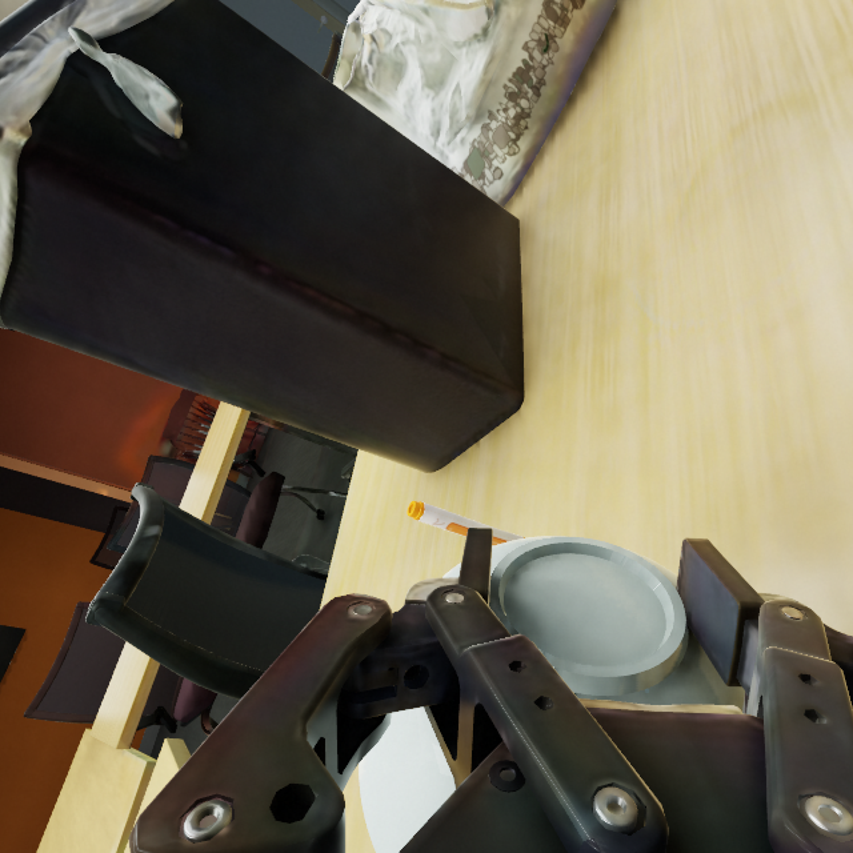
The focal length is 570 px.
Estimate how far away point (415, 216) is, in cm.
51.7
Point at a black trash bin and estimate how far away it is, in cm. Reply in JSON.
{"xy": [269, 219], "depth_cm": 40.1}
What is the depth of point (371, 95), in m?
0.68
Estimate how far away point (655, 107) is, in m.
0.50
